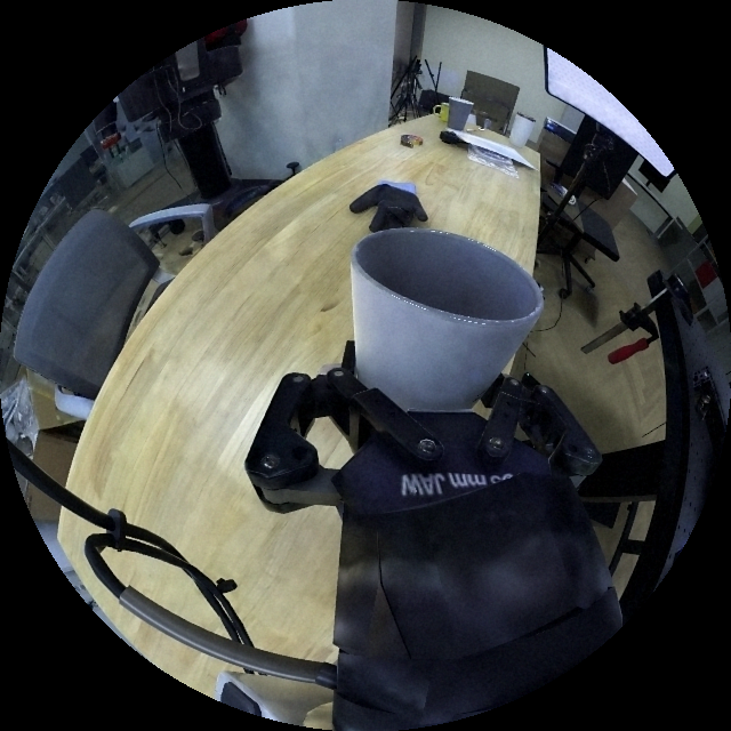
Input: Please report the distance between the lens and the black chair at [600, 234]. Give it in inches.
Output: Approximately 31.7 in.
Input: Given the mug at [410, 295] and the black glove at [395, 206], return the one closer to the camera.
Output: The mug is in front.
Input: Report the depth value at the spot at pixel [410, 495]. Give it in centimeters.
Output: I'd estimate 6.6 cm.
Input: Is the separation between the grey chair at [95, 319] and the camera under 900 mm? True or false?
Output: true
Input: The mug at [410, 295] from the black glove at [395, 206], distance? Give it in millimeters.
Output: I get 299 mm.
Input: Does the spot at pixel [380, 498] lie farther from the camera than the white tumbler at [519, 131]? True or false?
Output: false
